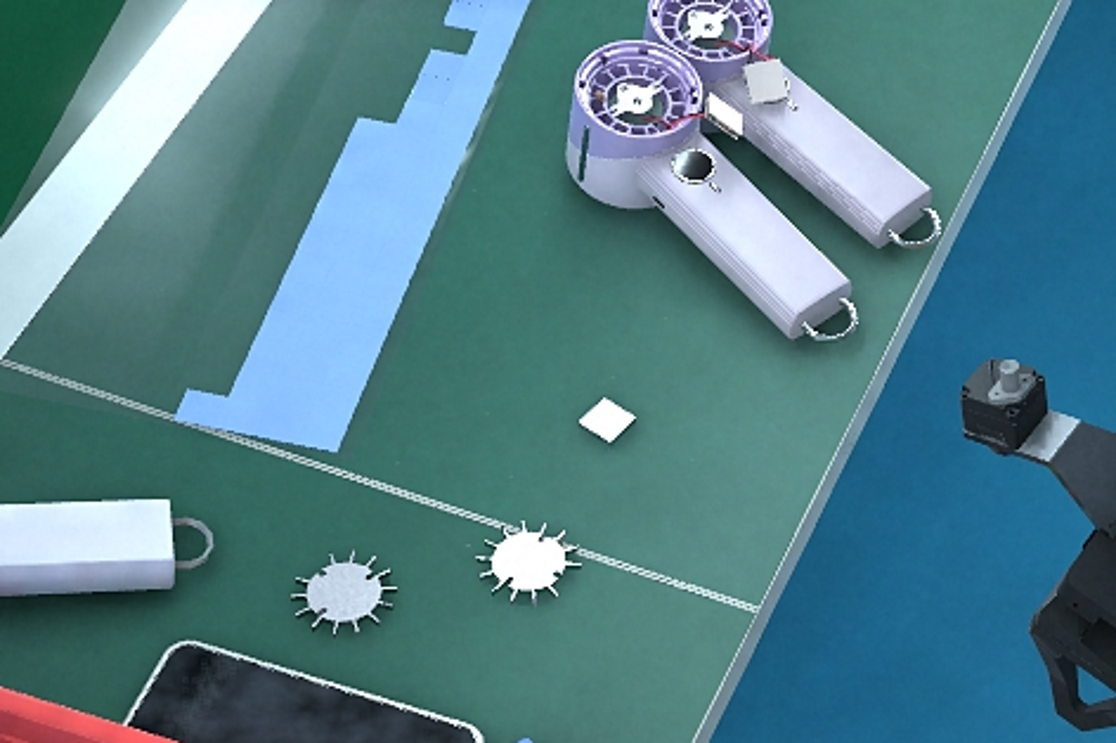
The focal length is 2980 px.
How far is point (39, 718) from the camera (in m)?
1.273
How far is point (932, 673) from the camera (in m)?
2.206
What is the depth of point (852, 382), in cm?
145.9
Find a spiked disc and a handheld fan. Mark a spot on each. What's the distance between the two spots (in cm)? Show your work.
Spiked disc: at (339, 585), depth ≈ 135.7 cm
Handheld fan: at (20, 559), depth ≈ 132.0 cm
Gap across the image ≈ 13.5 cm
Depth gap = 135.7 - 132.0 = 3.7 cm
Distance = √(gap across the image² + depth gap²) = √(13.5² + 3.7²) = 14.0 cm
